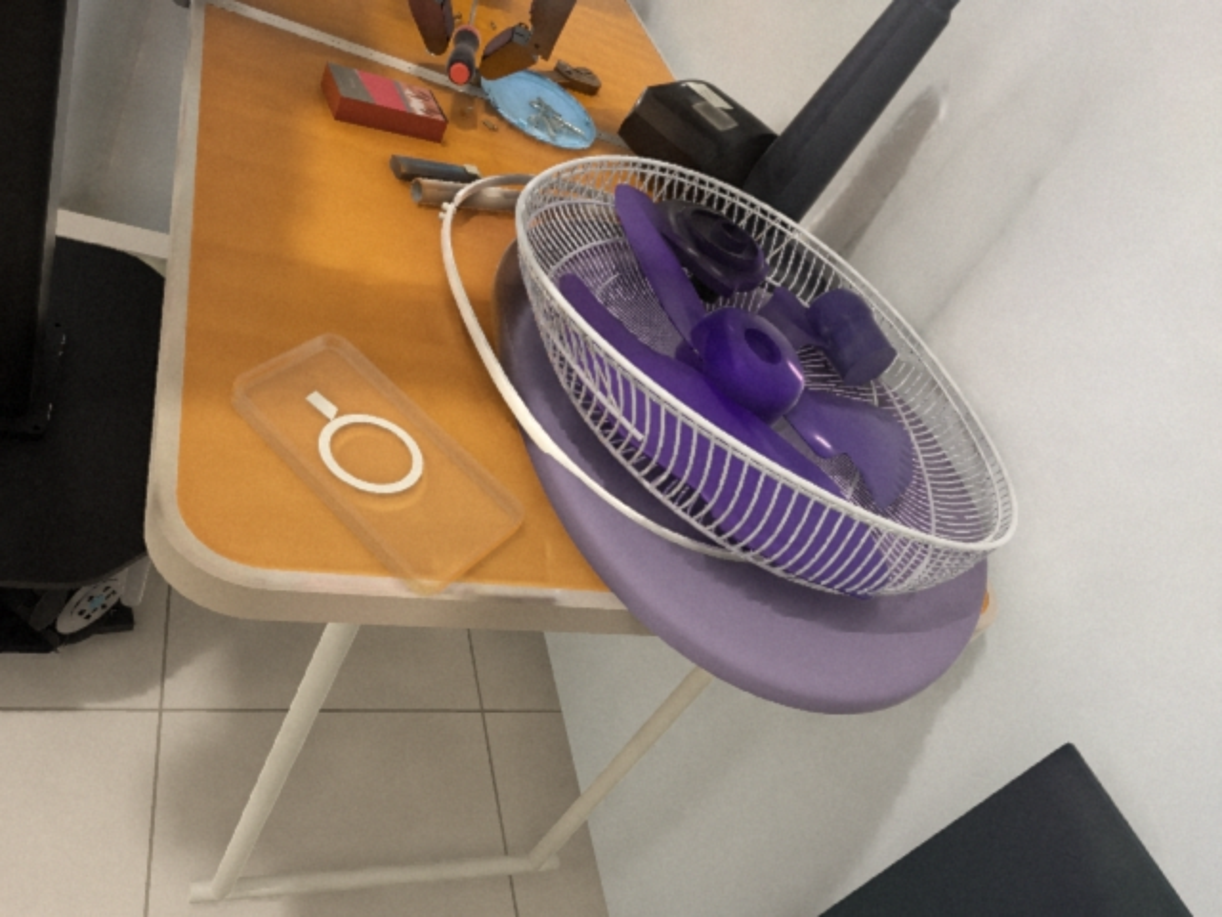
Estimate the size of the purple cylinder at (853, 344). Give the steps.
True span ≈ 8.7 cm
Endpoints: (820, 294), (876, 378)
Apparent span = √((876 − 820)² + (378 − 294)²) = 101 px
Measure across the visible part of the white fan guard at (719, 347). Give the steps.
True span ≈ 41.0 cm
Endpoints: (544, 172), (950, 578)
Apparent span = √((950 − 544)² + (578 − 172)²) = 574 px
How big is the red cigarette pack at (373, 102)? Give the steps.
True span ≈ 10.6 cm
Endpoints: (321, 88), (448, 122)
Apparent span = √((448 − 321)² + (122 − 88)²) = 131 px
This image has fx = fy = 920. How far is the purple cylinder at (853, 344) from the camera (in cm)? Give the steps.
Distance from the camera = focal length × true span / apparent span = 920 × 8.7 / 101 = 79.2 cm
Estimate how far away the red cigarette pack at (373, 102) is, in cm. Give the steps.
Distance from the camera = focal length × true span / apparent span = 920 × 10.6 / 131 = 74.4 cm
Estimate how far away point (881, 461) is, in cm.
67.5
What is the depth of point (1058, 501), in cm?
69.8
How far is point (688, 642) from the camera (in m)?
0.51
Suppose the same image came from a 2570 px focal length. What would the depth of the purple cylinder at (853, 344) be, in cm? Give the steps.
Distance from the camera = focal length × true span / apparent span = 2570 × 8.7 / 101 = 221.4 cm
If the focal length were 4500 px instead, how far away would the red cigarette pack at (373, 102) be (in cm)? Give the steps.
Distance from the camera = focal length × true span / apparent span = 4500 × 10.6 / 131 = 364.1 cm
